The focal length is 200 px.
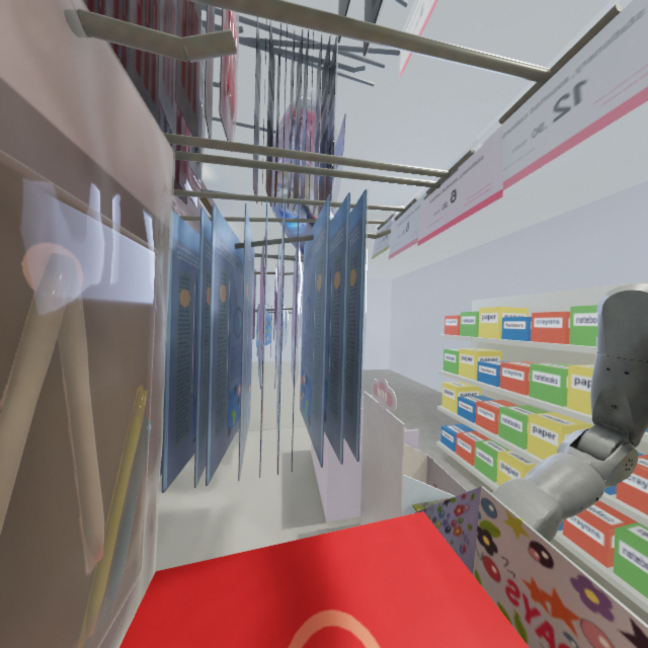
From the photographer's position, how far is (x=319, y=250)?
0.160 metres

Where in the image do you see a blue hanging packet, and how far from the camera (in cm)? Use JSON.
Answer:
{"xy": [315, 334], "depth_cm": 16.6}

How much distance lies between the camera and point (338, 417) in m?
0.147

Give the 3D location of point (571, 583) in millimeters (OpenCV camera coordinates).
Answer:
(101, 106, 82)

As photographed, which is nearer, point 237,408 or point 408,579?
point 408,579

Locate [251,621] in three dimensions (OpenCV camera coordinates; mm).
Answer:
(-31, 128, 87)

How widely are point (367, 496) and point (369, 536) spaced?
19.0 cm

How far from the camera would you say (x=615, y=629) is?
71 millimetres

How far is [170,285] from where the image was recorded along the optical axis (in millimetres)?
135

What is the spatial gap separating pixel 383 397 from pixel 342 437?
0.116 meters

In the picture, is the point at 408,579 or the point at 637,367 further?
the point at 637,367

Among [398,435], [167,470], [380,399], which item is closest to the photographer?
[167,470]

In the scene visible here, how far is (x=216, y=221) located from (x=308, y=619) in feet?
0.707

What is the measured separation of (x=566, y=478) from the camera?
1.681 feet

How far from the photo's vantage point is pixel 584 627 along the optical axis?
0.258 ft

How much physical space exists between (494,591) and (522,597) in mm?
22

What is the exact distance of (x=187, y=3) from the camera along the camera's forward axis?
15.3cm

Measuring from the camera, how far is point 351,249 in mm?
162

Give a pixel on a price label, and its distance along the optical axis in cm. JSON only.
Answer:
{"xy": [475, 172], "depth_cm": 15.4}
